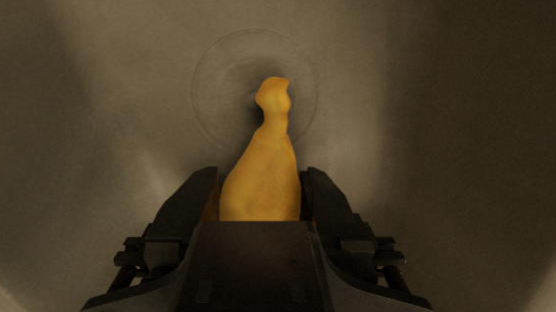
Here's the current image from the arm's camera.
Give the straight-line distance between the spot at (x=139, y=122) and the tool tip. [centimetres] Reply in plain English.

The spot at (x=139, y=122) lies roughly 6.9 cm from the fingertips.

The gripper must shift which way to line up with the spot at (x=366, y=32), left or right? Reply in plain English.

Compared with the jaws, the spot at (x=366, y=32) is off to the right.

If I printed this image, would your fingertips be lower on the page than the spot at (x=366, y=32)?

Yes.

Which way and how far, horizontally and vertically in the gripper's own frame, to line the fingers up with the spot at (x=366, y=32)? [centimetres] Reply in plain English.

The alignment correction needed for the spot at (x=366, y=32) in gripper coordinates is 4.6 cm to the right and 7.3 cm up.

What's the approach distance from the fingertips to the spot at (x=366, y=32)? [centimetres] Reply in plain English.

The gripper's remaining advance to be level with the spot at (x=366, y=32) is 1.0 cm.

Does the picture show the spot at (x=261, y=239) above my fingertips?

No.

